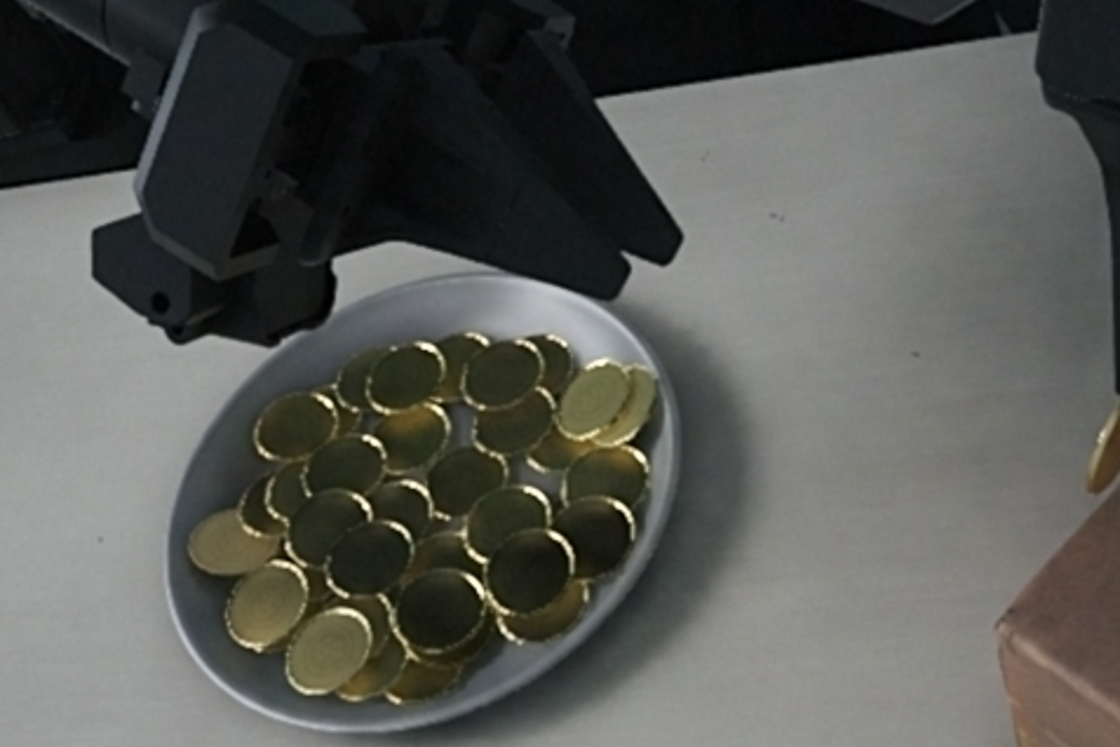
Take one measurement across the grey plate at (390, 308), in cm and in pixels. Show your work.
Actual size ≈ 20.1 cm
Edge pixels: (186, 648), (659, 357)
Size in the image = √((659 - 186)² + (648 - 357)²) = 555 px
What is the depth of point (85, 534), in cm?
60.6
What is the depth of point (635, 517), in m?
0.54
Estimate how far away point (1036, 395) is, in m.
0.53
